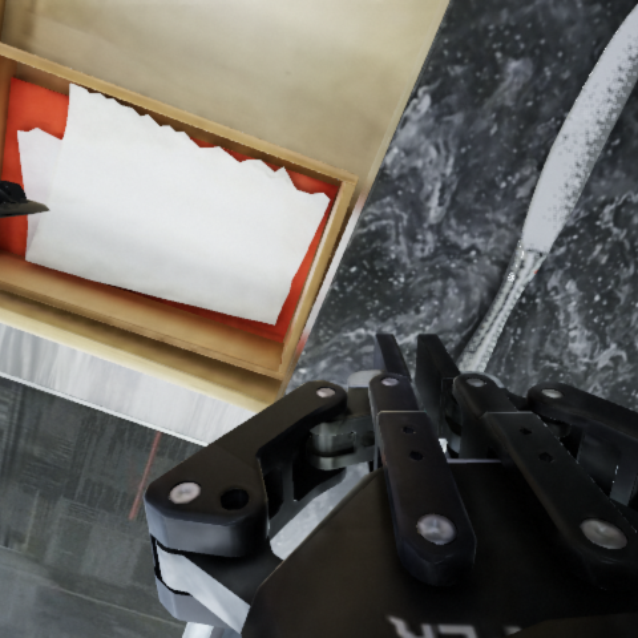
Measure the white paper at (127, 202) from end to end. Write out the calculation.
Actual size ≈ 22.0 cm
Edges: (20, 159), (297, 270)
Size in pixels = sqrt((297 - 20)^2 + (270 - 159)^2) = 298 px
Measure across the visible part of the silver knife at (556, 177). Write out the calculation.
Actual size ≈ 2.0 cm
Edges: (542, 170), (582, 191)
Size in pixels = sqrt((582 - 542)^2 + (191 - 170)^2) = 45 px
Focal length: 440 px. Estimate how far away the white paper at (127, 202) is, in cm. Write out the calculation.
Distance = focal length * actual size / size in pixels = 440 * 22.0 / 298 = 32.5 cm
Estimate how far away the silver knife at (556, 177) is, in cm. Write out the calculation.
Distance = focal length * actual size / size in pixels = 440 * 2.0 / 45 = 19.6 cm
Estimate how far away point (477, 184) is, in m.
0.196
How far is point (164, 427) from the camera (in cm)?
125.5
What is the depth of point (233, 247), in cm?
34.6
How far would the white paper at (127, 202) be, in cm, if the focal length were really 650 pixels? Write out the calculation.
Distance = focal length * actual size / size in pixels = 650 * 22.0 / 298 = 48.0 cm
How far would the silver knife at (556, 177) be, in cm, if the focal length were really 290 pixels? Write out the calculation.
Distance = focal length * actual size / size in pixels = 290 * 2.0 / 45 = 12.9 cm
